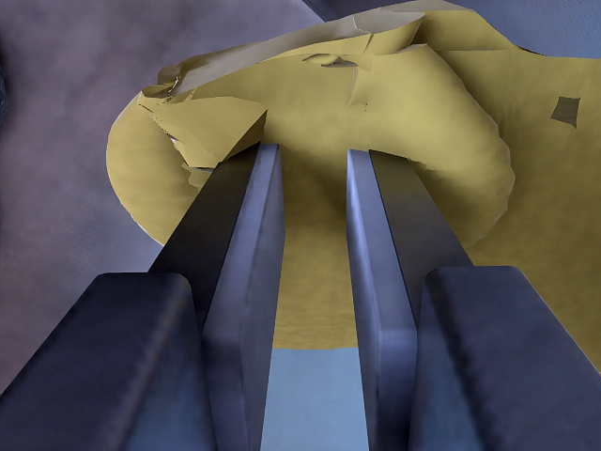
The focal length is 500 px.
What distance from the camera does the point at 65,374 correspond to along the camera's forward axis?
2.7 centimetres

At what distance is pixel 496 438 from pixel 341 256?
76 millimetres

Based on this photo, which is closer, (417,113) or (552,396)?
(552,396)

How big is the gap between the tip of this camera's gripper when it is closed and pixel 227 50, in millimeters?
35

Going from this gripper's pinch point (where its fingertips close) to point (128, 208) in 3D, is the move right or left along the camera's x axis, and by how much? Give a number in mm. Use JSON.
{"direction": "left", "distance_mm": 32}

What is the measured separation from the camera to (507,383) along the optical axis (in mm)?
25

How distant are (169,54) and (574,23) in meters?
0.223

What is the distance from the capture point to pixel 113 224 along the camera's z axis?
1.072 ft

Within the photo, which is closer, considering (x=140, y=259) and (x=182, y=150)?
(x=182, y=150)

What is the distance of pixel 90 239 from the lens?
1.066 feet

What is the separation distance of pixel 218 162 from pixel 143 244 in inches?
11.01

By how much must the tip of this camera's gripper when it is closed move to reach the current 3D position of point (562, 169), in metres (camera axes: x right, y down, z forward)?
(0.045, -0.004, 0.005)

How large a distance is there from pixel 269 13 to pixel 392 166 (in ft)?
0.940

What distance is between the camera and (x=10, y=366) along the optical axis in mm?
330

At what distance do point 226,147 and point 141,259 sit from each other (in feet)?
0.927

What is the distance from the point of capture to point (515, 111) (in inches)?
3.20

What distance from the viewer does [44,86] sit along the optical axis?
0.297 metres

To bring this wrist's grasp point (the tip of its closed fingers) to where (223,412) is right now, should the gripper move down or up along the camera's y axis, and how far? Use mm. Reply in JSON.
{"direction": "down", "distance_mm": 22}

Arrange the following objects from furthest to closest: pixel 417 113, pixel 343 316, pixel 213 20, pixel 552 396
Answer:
pixel 213 20 → pixel 343 316 → pixel 417 113 → pixel 552 396

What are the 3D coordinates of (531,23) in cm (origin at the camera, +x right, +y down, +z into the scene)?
(9.8, -8.6, 21.1)

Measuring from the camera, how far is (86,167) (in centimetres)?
31.4

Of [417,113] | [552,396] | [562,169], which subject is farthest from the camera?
[562,169]

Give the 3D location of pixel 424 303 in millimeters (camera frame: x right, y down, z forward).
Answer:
(9, 5, 35)

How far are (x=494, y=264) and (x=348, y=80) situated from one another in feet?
0.167

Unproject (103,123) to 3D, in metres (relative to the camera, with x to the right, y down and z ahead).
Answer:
(-0.120, -0.062, 0.311)

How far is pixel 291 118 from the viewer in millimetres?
76

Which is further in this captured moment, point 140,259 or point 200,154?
point 140,259
